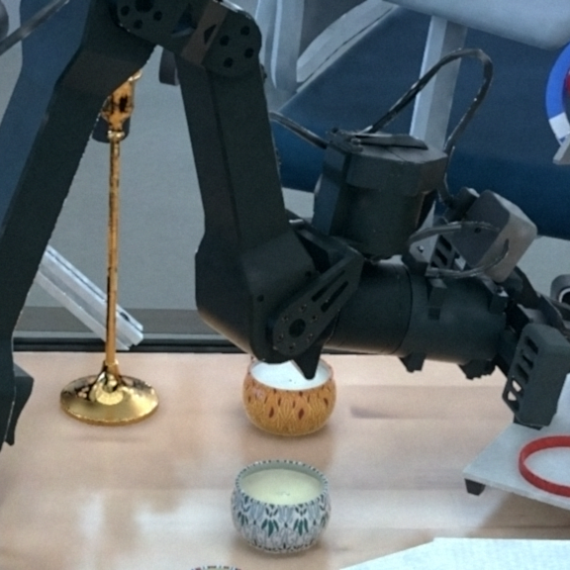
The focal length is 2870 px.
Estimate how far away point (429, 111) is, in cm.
303.1
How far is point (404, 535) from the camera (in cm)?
177.8
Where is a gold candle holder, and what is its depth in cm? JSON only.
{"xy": [105, 392], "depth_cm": 189.9}
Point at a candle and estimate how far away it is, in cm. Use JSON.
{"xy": [283, 493], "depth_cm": 176.0}
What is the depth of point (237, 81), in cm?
160.7
